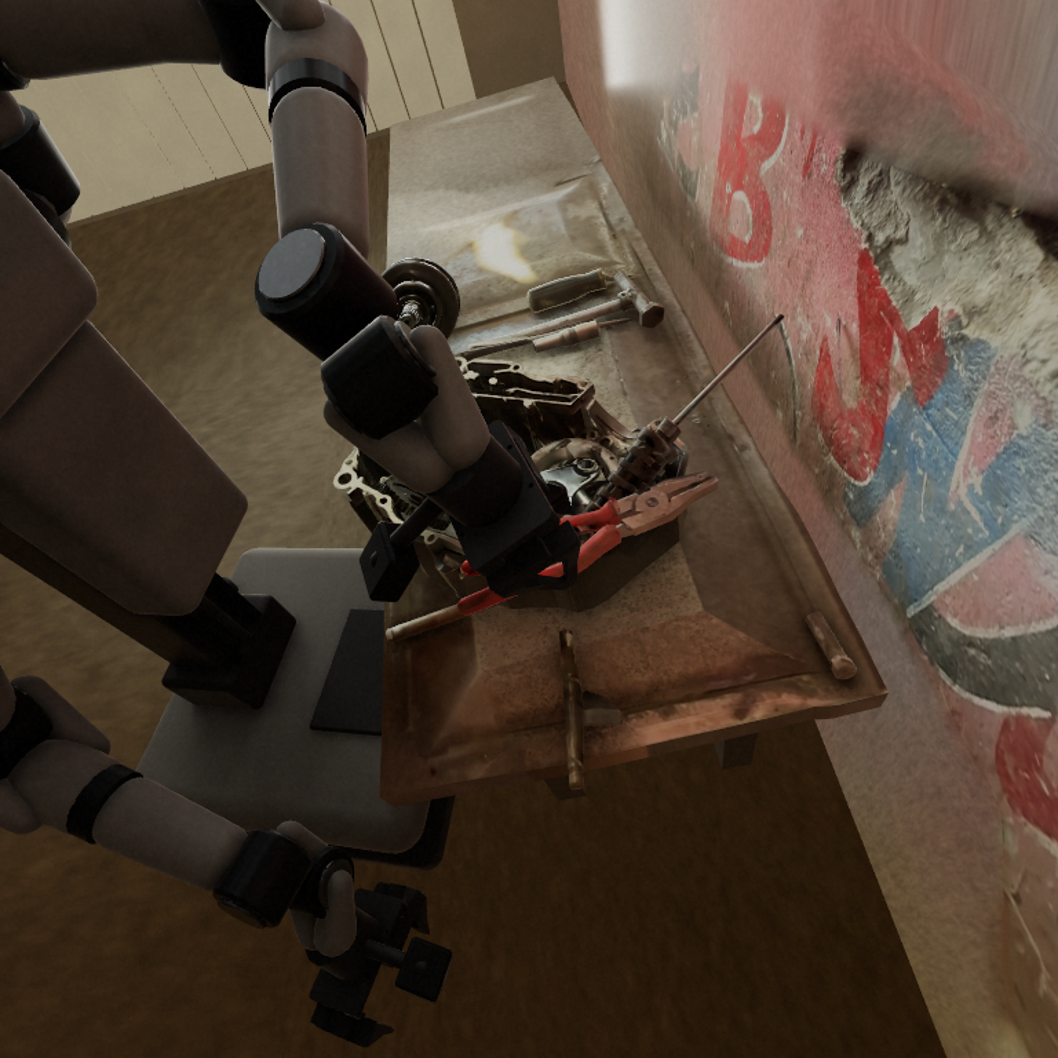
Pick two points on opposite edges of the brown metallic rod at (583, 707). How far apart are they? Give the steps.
Real size ≈ 4.1 cm
Edge pixels: (565, 709), (615, 706)
Size in the image = √((615 - 565)² + (709 - 706)²) = 50 px
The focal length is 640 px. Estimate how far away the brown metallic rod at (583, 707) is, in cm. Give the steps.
Depth = focal length × real size / size in the image = 640 × 4.1 / 50 = 52.5 cm
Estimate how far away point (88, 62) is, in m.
0.474
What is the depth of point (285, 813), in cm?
86.7
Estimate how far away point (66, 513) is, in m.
0.552
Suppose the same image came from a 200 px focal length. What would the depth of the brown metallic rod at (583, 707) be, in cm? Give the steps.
Depth = focal length × real size / size in the image = 200 × 4.1 / 50 = 16.4 cm
